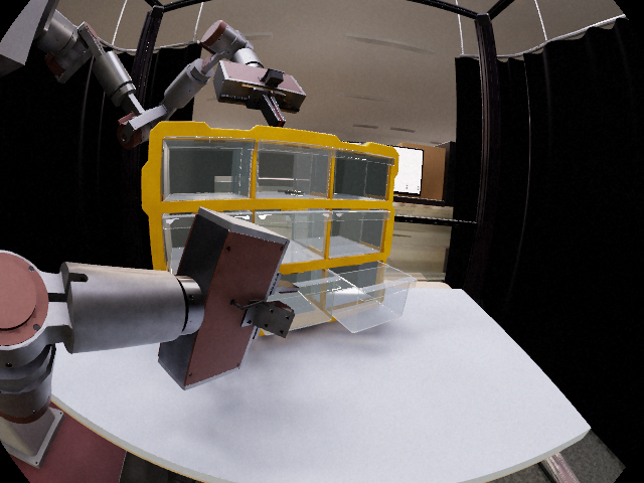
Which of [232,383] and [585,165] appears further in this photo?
[585,165]

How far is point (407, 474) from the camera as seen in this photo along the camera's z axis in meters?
0.163

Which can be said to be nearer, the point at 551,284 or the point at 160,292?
the point at 160,292

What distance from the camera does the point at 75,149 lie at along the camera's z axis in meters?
0.885

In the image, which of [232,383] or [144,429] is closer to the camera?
[144,429]

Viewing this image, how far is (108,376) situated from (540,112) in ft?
5.858

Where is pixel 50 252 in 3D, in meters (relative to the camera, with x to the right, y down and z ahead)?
(-1.359, 0.053, 0.799)

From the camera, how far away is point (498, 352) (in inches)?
13.36

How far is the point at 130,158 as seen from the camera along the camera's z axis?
3.627 feet

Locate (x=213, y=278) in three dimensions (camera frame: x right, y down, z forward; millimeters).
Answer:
(-77, 26, 173)

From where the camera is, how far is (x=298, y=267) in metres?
0.389

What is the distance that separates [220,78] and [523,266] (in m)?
1.500

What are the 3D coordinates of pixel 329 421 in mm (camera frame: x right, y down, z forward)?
(8, 194, 236)

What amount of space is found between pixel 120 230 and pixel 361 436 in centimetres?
181.1

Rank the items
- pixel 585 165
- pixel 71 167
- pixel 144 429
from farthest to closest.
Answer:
1. pixel 71 167
2. pixel 585 165
3. pixel 144 429

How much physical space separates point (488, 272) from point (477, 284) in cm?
17.7

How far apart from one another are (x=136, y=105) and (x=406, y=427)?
858 millimetres

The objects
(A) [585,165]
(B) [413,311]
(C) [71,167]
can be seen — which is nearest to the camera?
(B) [413,311]

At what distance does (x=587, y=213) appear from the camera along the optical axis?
0.705m

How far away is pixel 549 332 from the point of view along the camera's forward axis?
0.858m

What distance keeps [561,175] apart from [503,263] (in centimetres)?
63.0

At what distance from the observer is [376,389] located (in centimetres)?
28.5

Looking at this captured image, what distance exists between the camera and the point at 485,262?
121.8 centimetres
